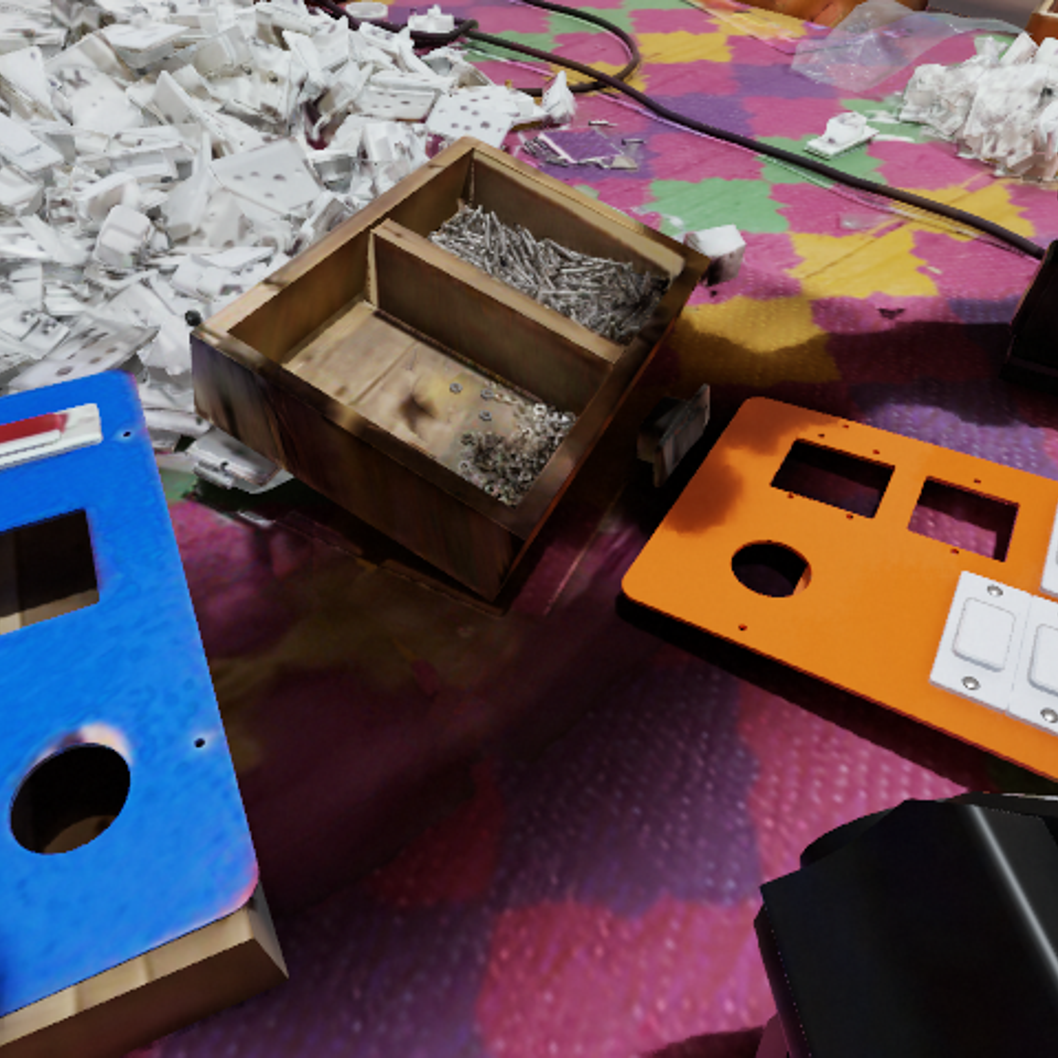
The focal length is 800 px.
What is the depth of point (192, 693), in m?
0.237
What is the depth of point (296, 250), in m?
0.460
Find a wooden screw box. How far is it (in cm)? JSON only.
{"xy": [303, 389], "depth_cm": 30.0}
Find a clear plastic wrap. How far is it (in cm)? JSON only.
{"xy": [898, 34], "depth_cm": 69.5}
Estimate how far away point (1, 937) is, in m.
0.194
